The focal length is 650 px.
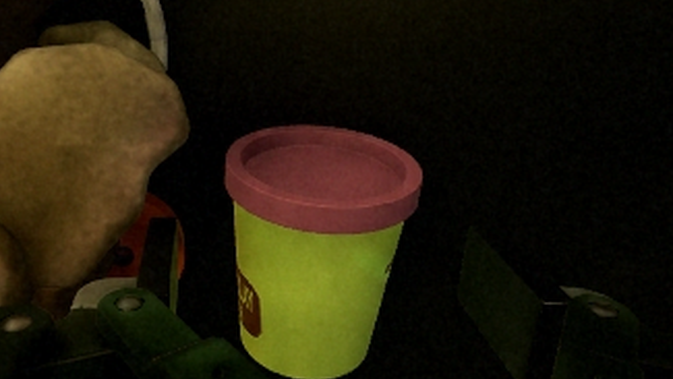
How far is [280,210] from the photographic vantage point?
146mm

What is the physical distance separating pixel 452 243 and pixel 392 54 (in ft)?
0.205

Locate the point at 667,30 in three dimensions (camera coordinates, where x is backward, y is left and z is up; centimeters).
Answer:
(-19.6, -9.1, 4.6)

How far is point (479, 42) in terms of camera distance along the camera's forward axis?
0.187m

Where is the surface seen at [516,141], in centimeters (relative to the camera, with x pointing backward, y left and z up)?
(-20.0, -5.1, 1.5)

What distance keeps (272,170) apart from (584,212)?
0.102 m

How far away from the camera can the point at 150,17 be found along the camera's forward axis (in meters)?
0.162

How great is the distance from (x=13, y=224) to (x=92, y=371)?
0.035 meters

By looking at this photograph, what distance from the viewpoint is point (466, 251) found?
17.1 centimetres

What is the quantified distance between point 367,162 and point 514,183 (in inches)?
2.05

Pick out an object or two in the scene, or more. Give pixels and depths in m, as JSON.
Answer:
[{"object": "yellow-green container", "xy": [326, 317], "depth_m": 0.164}]

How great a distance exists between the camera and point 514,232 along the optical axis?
0.211 meters

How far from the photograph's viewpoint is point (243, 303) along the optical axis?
0.570ft

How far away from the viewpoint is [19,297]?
4.76 inches

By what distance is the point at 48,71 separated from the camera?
0.118m
